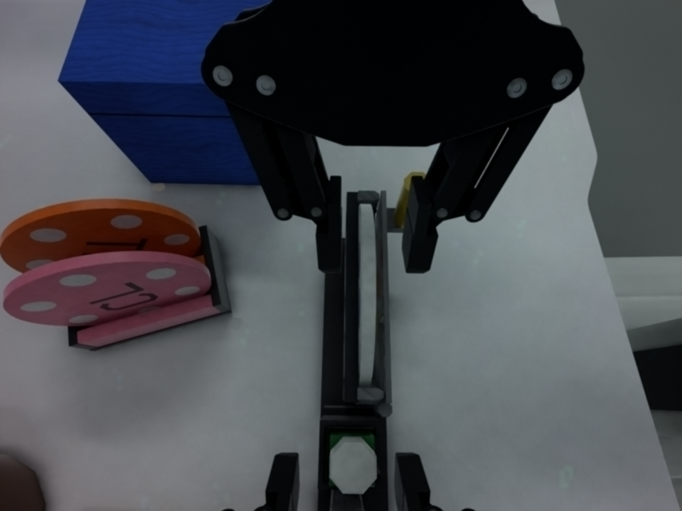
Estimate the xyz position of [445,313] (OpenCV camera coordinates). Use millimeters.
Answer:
(78, 43, 282)

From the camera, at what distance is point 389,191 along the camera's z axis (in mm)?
316

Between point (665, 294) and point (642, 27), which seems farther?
point (642, 27)

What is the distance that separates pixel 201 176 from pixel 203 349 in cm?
13.6

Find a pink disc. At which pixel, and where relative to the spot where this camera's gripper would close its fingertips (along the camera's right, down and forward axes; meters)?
[96, 277], offset (-0.126, -0.067, 0.054)

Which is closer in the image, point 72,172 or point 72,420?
point 72,420

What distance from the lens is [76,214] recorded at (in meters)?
0.191

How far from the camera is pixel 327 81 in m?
0.091

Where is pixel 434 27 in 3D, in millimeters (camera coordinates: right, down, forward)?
(21, -50, 83)

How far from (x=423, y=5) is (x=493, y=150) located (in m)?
0.054

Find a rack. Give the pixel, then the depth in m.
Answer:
(204,311), 0.260 m

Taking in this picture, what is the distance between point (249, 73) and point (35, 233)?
0.175 metres

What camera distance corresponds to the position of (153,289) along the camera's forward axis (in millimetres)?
228

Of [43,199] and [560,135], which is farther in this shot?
[560,135]

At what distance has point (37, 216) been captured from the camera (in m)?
0.187

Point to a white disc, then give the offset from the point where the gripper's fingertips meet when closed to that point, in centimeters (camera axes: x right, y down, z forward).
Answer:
(368, 293), offset (1.0, -6.1, 3.0)

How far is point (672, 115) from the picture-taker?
1.262 metres

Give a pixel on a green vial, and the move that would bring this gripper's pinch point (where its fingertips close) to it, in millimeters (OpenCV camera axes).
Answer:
[355,462], offset (4, 6, 16)

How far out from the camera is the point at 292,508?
12.0cm

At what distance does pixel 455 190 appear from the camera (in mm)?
113

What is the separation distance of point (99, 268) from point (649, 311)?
84.8 cm
